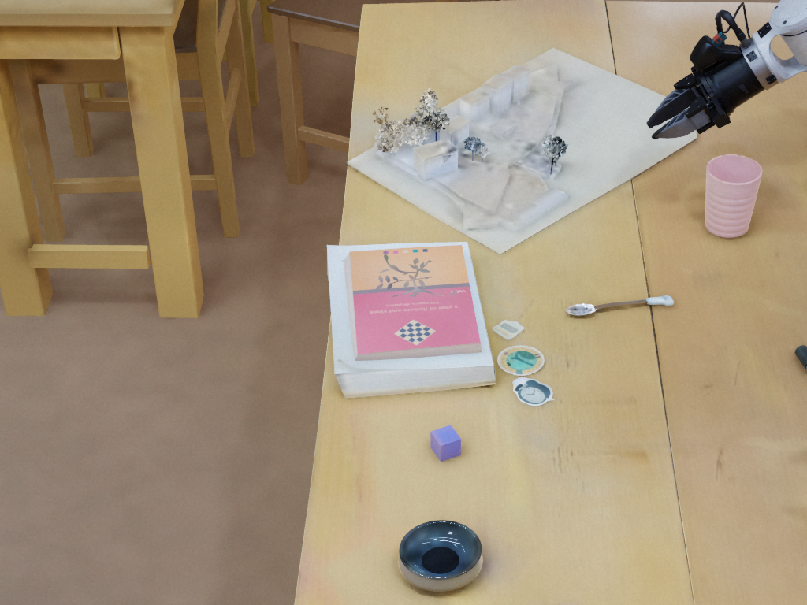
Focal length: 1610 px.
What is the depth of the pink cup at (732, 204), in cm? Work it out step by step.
Real size ~ 12.2 cm
Edge pixels: (732, 237), (734, 154)
Size in pixels = sqrt((734 - 732)**2 + (237 - 154)**2) = 83 px
Depth = focal length * real size / size in pixels = 1610 * 12.2 / 83 = 236.7 cm
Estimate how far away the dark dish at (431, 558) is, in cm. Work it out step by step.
Real size ~ 9.5 cm
Edge pixels: (398, 555), (482, 555)
Size in pixels = 482 - 398 = 84 px
Depth = focal length * real size / size in pixels = 1610 * 9.5 / 84 = 182.1 cm
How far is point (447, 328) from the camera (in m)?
2.135
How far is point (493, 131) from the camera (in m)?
2.586
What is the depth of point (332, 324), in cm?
217.8
